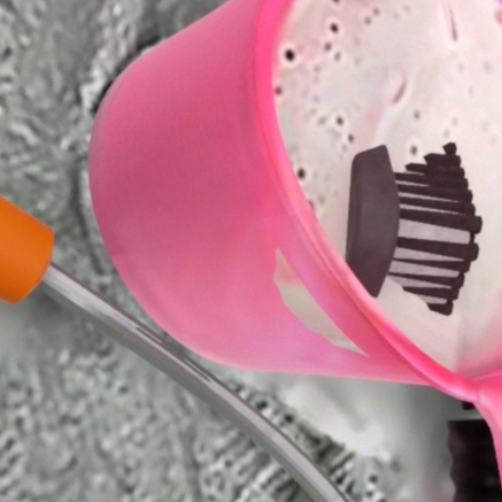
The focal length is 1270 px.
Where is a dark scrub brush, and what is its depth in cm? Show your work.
Location: (393, 210)
Edge pixels: (347, 222), (481, 231)
Size in the image = √((481 − 347)² + (231 − 222)²) = 134 px
Actual size ≈ 3.7 cm
Depth = focal length × actual size / size in the image = 1270 × 3.7 / 134 = 35.1 cm
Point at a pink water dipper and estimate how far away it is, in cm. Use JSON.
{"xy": [209, 120], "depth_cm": 33.9}
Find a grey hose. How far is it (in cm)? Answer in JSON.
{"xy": [291, 456], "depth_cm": 41.4}
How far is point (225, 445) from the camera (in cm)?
42.3
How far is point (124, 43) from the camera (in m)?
0.424
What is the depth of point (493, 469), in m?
0.455
